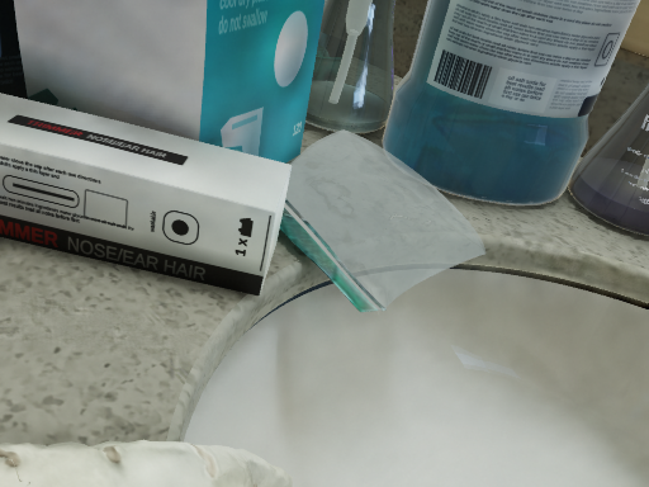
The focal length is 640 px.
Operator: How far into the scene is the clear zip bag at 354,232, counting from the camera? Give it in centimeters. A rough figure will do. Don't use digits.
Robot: thirty centimetres
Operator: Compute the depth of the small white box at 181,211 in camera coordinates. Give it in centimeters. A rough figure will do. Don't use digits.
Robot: twenty-four centimetres
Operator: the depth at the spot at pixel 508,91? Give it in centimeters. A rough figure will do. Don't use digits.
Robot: thirty-four centimetres
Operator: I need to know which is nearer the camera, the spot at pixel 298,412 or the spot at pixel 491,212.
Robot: the spot at pixel 298,412
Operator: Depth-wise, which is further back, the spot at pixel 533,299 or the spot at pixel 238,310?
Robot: the spot at pixel 533,299
